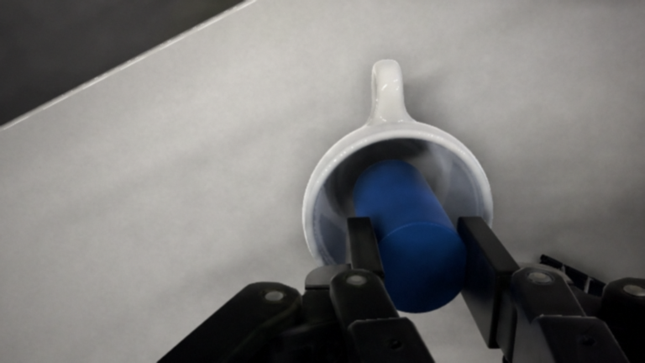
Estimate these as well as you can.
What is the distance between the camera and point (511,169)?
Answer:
23.2 cm
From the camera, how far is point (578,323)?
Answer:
10.1 cm
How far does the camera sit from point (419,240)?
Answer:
15.8 cm
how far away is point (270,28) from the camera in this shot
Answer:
21.1 cm
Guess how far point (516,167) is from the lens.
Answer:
23.2 cm
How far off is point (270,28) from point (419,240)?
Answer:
10.2 cm
